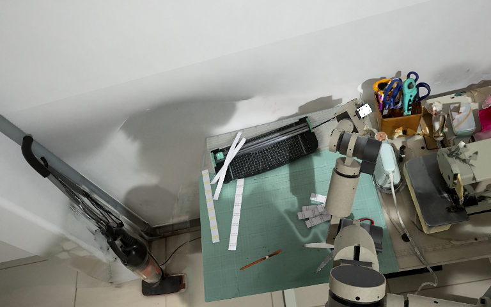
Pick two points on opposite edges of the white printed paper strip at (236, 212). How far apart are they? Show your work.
Real size ≈ 25.1 cm
Edge pixels: (232, 249), (241, 179)
Apparent size = sqrt((241 - 232)^2 + (249 - 179)^2) = 71 px
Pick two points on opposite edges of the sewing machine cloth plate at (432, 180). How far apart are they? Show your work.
Real size ≈ 21.8 cm
Edge pixels: (424, 156), (448, 225)
Apparent size = sqrt((448 - 424)^2 + (225 - 156)^2) = 73 px
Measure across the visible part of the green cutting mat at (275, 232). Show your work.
Real size ≈ 40.4 cm
Edge pixels: (266, 172), (285, 289)
Apparent size = sqrt((285 - 266)^2 + (289 - 172)^2) = 119 px
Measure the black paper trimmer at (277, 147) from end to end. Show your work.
Real size ≈ 33.3 cm
Edge pixels: (227, 167), (314, 133)
Apparent size = sqrt((314 - 227)^2 + (167 - 133)^2) = 93 px
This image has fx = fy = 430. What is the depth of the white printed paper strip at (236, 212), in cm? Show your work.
Distance = focal length * real size / apparent size = 430 * 25.1 / 71 = 152.0 cm
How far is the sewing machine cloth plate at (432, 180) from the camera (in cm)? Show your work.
Distance = focal length * real size / apparent size = 430 * 21.8 / 73 = 128.4 cm
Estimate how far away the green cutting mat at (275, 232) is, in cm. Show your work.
Distance = focal length * real size / apparent size = 430 * 40.4 / 119 = 146.0 cm
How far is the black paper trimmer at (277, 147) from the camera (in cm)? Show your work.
Distance = focal length * real size / apparent size = 430 * 33.3 / 93 = 154.0 cm
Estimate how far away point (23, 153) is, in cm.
142.3
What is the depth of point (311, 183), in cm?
144.3
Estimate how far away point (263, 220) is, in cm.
142.3
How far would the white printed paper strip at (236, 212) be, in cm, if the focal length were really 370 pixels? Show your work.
Distance = focal length * real size / apparent size = 370 * 25.1 / 71 = 130.8 cm
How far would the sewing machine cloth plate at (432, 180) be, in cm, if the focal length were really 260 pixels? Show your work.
Distance = focal length * real size / apparent size = 260 * 21.8 / 73 = 77.6 cm
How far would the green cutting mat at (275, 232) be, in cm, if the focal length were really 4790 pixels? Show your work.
Distance = focal length * real size / apparent size = 4790 * 40.4 / 119 = 1626.2 cm
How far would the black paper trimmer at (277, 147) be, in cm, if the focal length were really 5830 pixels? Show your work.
Distance = focal length * real size / apparent size = 5830 * 33.3 / 93 = 2087.5 cm
